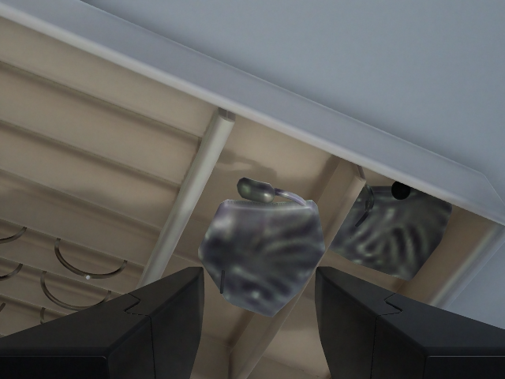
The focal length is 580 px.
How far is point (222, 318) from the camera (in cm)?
20.9
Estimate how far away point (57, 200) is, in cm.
16.8
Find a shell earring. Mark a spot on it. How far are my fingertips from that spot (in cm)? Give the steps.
Where the fingertips would meet: at (265, 278), depth ≈ 15.6 cm
Shell earring: at (255, 270), depth ≈ 15.2 cm
Ahead = object depth - fingertip depth = 15.2 - 15.6 = -0.4 cm
Right of the fingertips ≈ -0.3 cm
Down from the fingertips ≈ -0.3 cm
Straight-line distance = sqrt(ahead^2 + right^2 + down^2) = sqrt((-0.4)^2 + (-0.3)^2 + (-0.3)^2) = 0.6 cm
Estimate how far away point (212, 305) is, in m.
0.205
